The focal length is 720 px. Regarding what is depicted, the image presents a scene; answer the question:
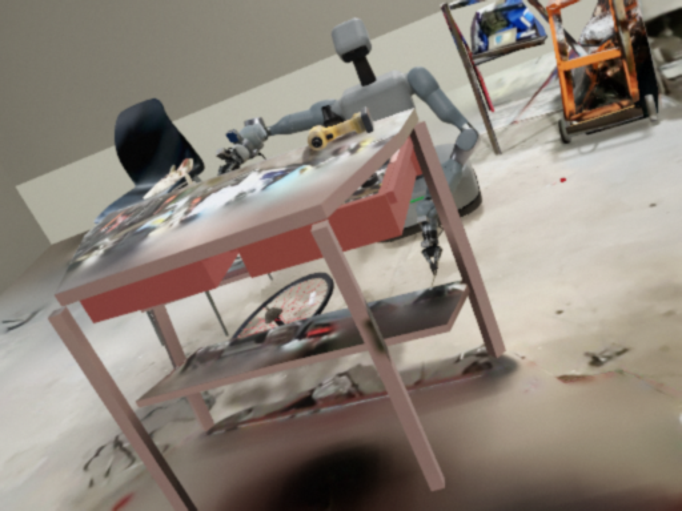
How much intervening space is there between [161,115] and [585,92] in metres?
2.200

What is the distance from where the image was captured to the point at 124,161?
3553 mm

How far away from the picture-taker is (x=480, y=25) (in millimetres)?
3901

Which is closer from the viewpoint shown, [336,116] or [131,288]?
[131,288]

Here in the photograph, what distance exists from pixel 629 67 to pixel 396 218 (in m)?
2.263

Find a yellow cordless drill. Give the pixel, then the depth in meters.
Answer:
(321, 135), 2.071 meters

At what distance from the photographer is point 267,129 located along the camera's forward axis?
3.238m

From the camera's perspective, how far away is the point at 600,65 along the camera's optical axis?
3.787 metres

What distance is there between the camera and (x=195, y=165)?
3428 millimetres

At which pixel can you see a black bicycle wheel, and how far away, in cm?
(271, 316), 309.0 cm

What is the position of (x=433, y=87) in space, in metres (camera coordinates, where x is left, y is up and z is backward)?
(-0.400, 0.728, -3.109)

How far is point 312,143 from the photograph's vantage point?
2073mm

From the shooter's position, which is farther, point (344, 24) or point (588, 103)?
point (588, 103)

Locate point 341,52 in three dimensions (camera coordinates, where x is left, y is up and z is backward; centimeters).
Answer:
(-0.3, 86.0, -304.5)

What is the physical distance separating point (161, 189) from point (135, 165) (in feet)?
0.960

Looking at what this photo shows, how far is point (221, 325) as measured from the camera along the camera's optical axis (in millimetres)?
3371

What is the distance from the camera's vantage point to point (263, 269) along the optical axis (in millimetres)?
1975

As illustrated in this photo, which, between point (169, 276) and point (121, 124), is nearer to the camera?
point (169, 276)

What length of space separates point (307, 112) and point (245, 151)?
1.740 ft
